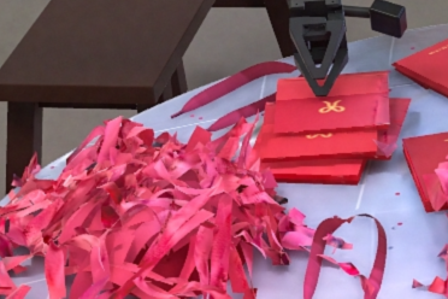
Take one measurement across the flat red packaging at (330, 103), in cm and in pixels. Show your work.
Actual span ≈ 13.8 cm
Opposite edges: (275, 108), (388, 99)
Apparent span = √((388 − 275)² + (108 − 99)²) = 113 px
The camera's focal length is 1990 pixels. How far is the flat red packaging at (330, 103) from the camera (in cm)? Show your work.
Depth = focal length × actual span / apparent span = 1990 × 13.8 / 113 = 243.0 cm
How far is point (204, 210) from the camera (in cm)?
217.9
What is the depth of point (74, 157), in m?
2.436
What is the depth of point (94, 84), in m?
3.295
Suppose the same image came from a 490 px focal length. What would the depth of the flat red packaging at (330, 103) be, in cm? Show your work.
Depth = focal length × actual span / apparent span = 490 × 13.8 / 113 = 59.8 cm
